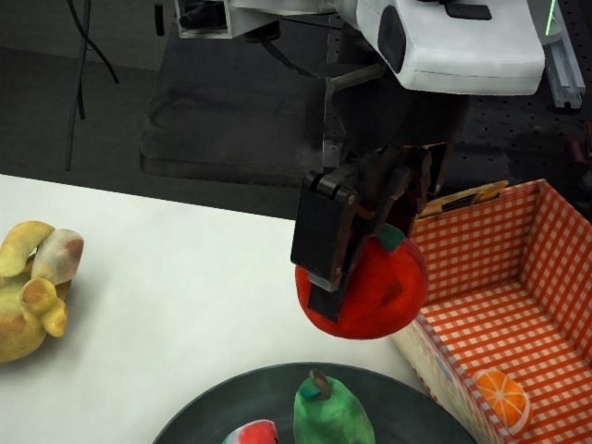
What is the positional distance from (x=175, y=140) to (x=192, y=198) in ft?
3.834

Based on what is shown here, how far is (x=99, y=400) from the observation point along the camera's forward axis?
0.719 m

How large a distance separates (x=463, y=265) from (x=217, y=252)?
0.221 metres

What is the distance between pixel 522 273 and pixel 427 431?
7.66 inches

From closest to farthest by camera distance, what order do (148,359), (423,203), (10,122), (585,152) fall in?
(423,203) → (148,359) → (585,152) → (10,122)

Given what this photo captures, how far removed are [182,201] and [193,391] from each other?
1.374 metres

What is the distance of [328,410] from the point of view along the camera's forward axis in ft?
2.053

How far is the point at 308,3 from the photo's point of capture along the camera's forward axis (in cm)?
48.4

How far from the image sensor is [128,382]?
73.3 cm

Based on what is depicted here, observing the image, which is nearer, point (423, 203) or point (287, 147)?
point (423, 203)

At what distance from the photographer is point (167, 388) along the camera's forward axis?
0.730 metres

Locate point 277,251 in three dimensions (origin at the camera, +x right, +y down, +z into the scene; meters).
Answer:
(-0.016, 0.027, 0.853)

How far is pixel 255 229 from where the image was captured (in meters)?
0.874

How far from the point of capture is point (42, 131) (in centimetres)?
225.1

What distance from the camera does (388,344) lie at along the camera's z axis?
775 millimetres

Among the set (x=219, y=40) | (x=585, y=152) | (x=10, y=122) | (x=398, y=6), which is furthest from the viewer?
(x=10, y=122)

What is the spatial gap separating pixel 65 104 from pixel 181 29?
194.1cm

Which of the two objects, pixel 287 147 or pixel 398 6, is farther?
pixel 287 147

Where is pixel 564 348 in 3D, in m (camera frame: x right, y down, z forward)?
(0.220, 0.103, 0.767)

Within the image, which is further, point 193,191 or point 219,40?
point 193,191

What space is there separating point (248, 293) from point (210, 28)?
1.214 feet

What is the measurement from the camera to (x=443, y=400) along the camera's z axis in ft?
2.334

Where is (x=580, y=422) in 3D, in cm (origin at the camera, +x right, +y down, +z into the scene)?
(21.6, 15.2, 71.1)
